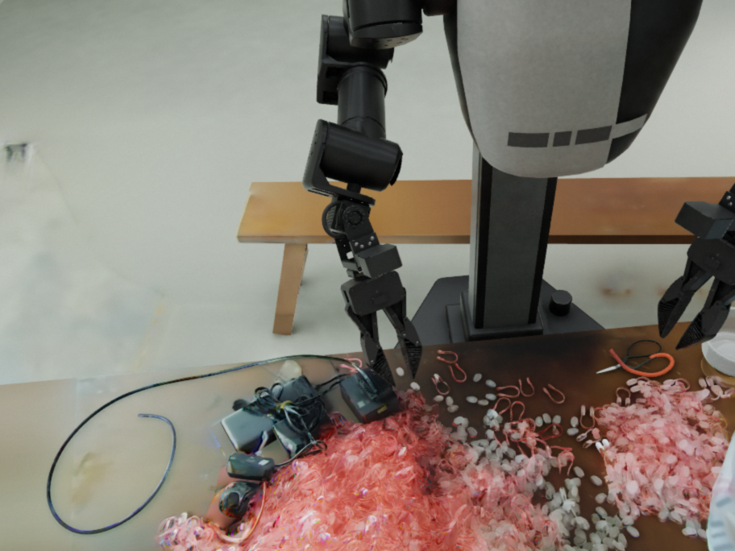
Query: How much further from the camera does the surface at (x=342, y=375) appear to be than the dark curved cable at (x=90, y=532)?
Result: Around 5.6in deeper.
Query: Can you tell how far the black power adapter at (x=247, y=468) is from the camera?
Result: Looks like 37.5in.
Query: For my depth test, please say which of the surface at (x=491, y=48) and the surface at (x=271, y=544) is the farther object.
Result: That would be the surface at (x=271, y=544).
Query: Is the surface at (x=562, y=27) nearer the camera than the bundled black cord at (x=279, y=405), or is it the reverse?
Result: The surface at (x=562, y=27) is closer.
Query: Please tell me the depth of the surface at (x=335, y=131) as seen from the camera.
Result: 34.9in or so.
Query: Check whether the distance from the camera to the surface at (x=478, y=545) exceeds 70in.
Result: no
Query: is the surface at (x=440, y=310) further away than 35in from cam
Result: yes
